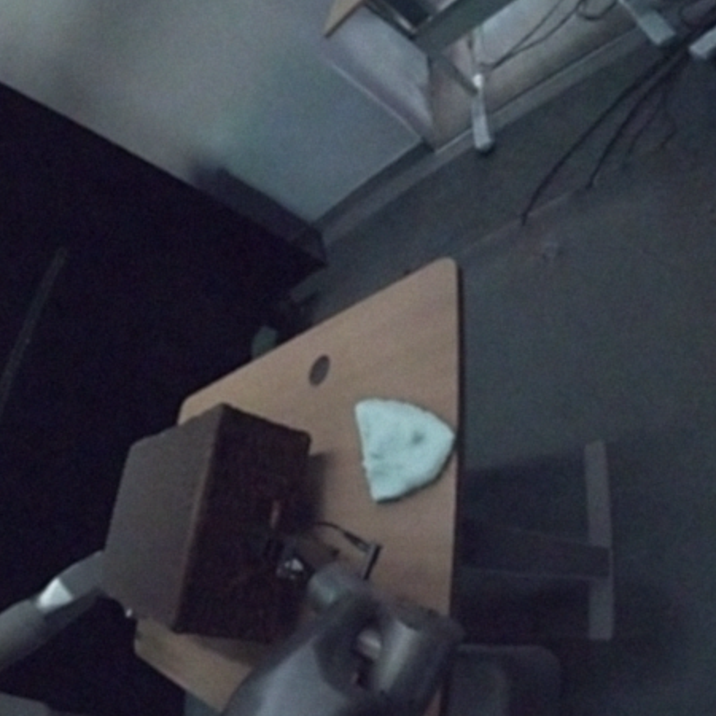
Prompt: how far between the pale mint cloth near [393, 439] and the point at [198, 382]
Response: 1731 mm

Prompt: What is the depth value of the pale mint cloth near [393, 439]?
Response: 509 mm

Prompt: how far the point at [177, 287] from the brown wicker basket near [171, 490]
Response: 1805 mm

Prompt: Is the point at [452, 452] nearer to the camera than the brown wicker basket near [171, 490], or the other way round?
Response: the point at [452, 452]

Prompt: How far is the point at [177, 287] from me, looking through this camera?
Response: 2180 mm

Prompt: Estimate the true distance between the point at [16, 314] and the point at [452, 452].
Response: 1822 mm

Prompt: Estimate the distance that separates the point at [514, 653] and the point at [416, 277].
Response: 651 mm

